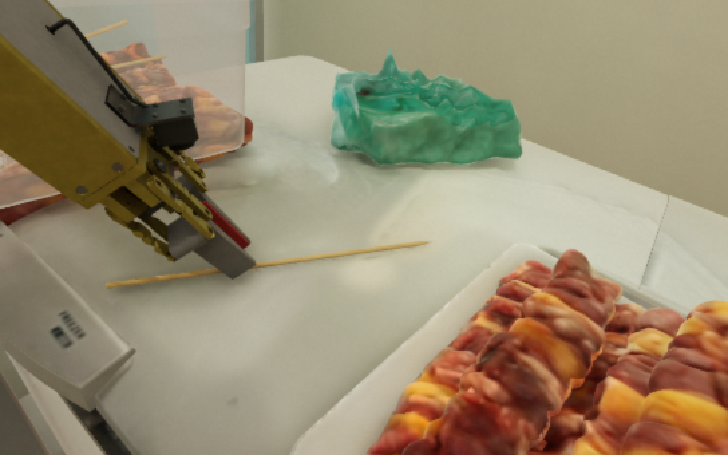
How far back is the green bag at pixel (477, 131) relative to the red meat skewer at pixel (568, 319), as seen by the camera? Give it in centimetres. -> 27.0 cm
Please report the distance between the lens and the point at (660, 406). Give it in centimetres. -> 19.5 cm
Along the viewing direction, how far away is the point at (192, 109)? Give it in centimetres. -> 25.9 cm
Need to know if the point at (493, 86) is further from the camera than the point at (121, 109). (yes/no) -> yes
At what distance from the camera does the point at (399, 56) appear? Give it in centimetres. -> 110.1 cm
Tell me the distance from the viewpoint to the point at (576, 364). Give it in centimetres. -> 24.3 cm
